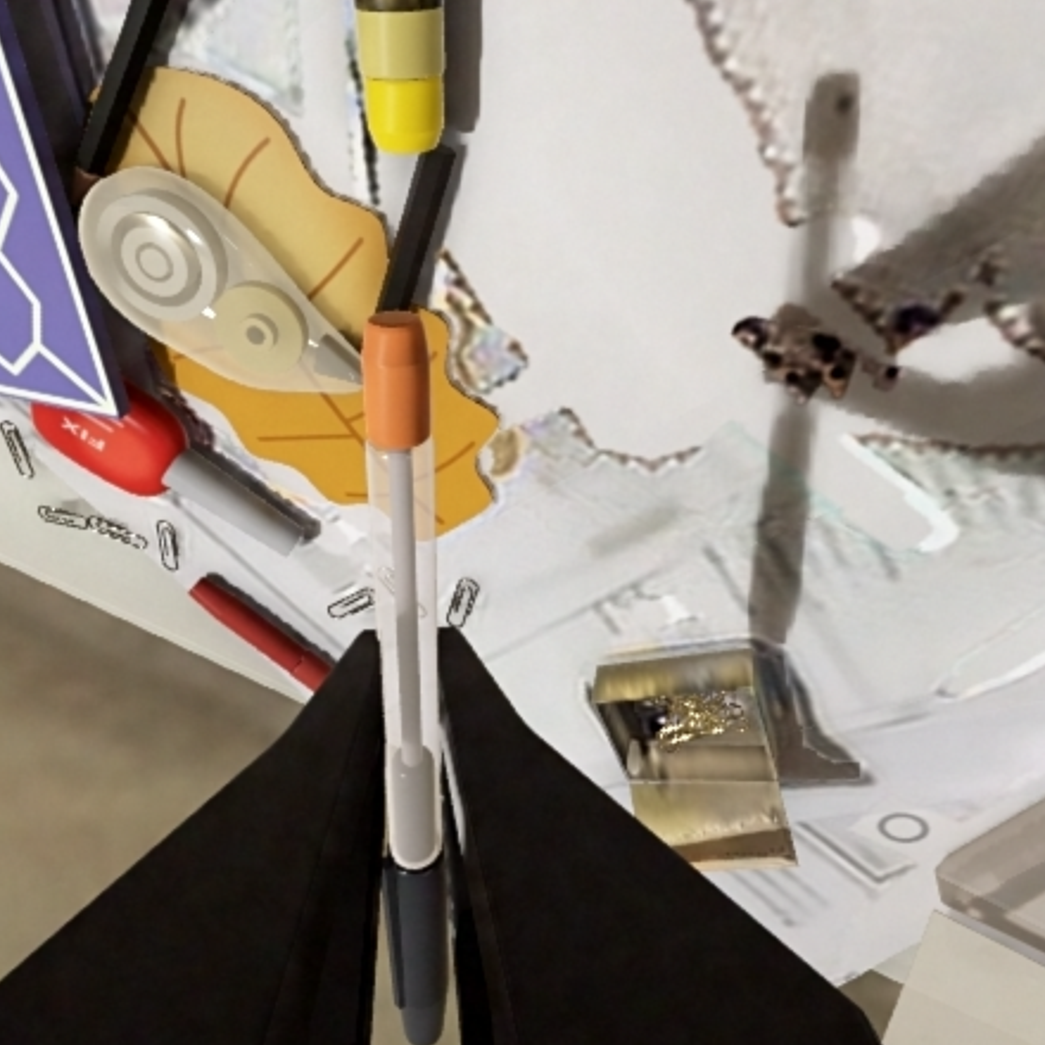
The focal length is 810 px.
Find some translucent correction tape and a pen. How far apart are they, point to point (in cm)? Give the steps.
Translucent correction tape: at (160, 264), depth ≈ 20.0 cm
Pen: at (395, 509), depth ≈ 9.6 cm
Offset in the image plane ≈ 8.4 cm
Depth offset = 20.0 − 9.6 = 10.4 cm
Distance = √(offset in the image plane² + depth offset²) = √(8.4² + 10.4²) = 13.4 cm
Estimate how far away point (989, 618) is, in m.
0.210
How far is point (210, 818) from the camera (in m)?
0.064
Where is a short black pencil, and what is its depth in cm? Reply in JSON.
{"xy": [416, 224], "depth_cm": 18.4}
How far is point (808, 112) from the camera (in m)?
0.160
